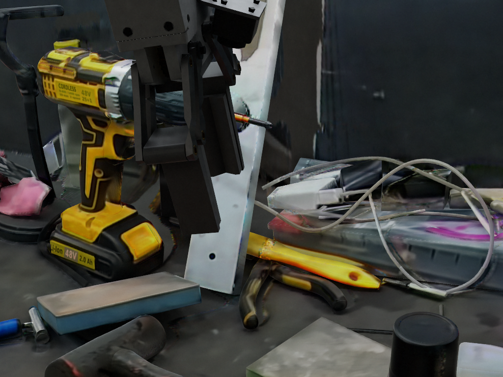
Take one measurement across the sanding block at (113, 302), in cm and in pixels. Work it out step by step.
True span ≈ 13.4 cm
Edges: (42, 317), (199, 286)
Span in the image = √((199 − 42)² + (317 − 286)²) = 160 px
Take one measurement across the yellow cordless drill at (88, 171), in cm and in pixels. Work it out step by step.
True span ≈ 22.0 cm
Edges: (67, 46), (107, 281)
Span in the image = √((107 − 67)² + (281 − 46)²) = 238 px
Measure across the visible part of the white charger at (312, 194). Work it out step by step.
True span ≈ 7.7 cm
Edges: (267, 201), (342, 190)
Span in the image = √((342 − 267)² + (201 − 190)²) = 76 px
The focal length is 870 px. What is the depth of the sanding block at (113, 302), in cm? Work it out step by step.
Depth = focal length × true span ÷ span in the image = 870 × 13.4 ÷ 160 = 72.9 cm
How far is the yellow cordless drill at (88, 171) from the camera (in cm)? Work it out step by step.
Depth = focal length × true span ÷ span in the image = 870 × 22.0 ÷ 238 = 80.4 cm
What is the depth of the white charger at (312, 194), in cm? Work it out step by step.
Depth = focal length × true span ÷ span in the image = 870 × 7.7 ÷ 76 = 88.1 cm
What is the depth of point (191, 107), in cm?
47.1
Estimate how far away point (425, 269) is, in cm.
82.1
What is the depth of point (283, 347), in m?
0.705
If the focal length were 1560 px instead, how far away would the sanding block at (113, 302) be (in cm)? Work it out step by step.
Depth = focal length × true span ÷ span in the image = 1560 × 13.4 ÷ 160 = 130.7 cm
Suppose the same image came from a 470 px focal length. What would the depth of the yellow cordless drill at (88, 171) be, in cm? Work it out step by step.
Depth = focal length × true span ÷ span in the image = 470 × 22.0 ÷ 238 = 43.4 cm
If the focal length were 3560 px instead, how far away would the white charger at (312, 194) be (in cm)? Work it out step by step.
Depth = focal length × true span ÷ span in the image = 3560 × 7.7 ÷ 76 = 360.7 cm
